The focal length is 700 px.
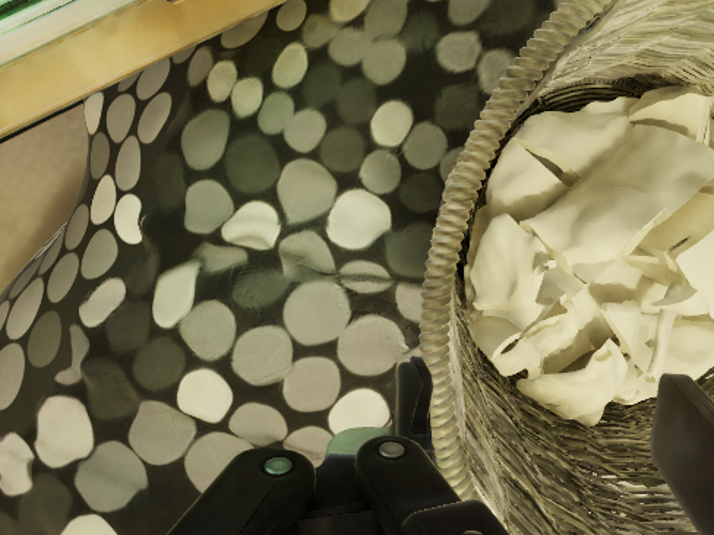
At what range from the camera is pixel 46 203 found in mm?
1182

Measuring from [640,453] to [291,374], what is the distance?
0.225m

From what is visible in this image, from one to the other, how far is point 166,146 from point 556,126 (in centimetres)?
28.8

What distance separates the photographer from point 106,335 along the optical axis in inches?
21.10

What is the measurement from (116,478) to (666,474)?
46.3 centimetres

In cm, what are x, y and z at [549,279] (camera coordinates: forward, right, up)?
(37.6, 10.5, -0.7)

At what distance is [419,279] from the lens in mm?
459

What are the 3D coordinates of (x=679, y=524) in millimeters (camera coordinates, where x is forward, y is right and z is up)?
(318, 149, -118)

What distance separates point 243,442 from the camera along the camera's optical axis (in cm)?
51.1

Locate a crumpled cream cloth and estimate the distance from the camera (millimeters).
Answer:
(640,256), 359 millimeters

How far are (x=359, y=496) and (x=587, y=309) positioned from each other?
28.7cm

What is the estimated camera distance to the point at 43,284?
0.615 meters

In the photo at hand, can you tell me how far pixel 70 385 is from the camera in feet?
1.834

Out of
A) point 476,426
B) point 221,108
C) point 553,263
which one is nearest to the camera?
point 476,426

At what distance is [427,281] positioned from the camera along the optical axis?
0.630 ft

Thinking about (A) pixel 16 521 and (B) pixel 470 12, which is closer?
(B) pixel 470 12

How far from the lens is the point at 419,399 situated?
138mm

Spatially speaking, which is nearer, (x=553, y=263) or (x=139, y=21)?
(x=553, y=263)
